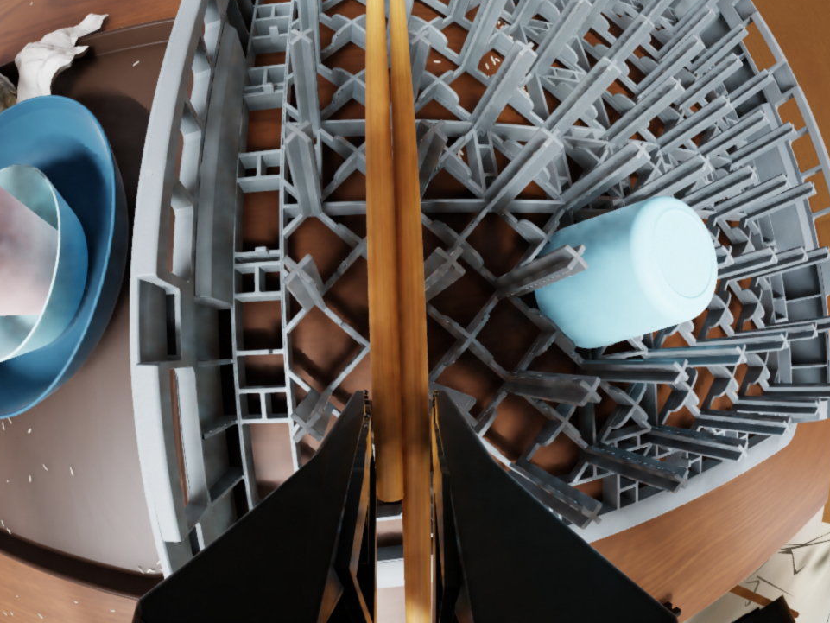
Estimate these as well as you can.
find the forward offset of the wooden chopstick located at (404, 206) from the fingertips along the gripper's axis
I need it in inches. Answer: approx. 1.2 inches
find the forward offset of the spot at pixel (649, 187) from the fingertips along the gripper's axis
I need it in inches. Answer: approx. 5.9 inches
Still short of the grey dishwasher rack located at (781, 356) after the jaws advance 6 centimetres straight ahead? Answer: yes
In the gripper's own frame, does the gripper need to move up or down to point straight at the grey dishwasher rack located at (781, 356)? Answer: down
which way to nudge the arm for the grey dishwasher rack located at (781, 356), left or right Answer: right
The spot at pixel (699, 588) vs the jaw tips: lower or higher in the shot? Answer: lower
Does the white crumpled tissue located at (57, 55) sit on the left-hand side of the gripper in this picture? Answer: yes
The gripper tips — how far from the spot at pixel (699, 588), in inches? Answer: approx. 15.4 inches
